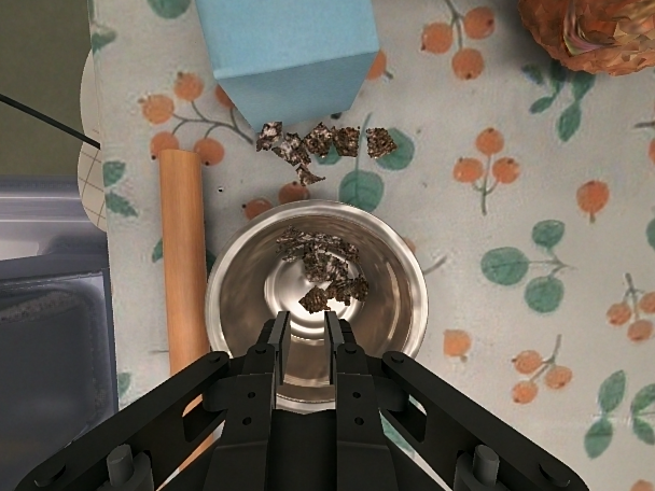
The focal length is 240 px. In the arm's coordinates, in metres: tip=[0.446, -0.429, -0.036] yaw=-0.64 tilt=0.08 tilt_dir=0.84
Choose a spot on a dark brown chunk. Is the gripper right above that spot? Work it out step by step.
Dark brown chunk: pixel (354, 291)
Going straight down, the gripper lands at: (307, 304)
Gap right in the picture ≈ 0.035 m
Gap up in the picture ≈ 0.013 m
Picture right, in the arm's axes = (cos(yaw), sin(yaw)) = (cos(-0.64), sin(-0.64)) = (0.802, -0.597)
Picture up, in the arm's axes = (-sin(yaw), cos(yaw)) = (0.597, 0.802)
Move = gap right * picture right + gap up * picture up = 0.035 * (0.802, -0.597) + 0.013 * (0.597, 0.802) = (0.036, -0.010) m
Target = tip + move = (0.446, -0.429) + (0.036, -0.010) = (0.482, -0.439) m
Distance to move = sqrt(0.036^2 + (-0.010)^2) = 0.037 m
Lined up (within 0.02 m)? 0.037 >= 0.02, so no
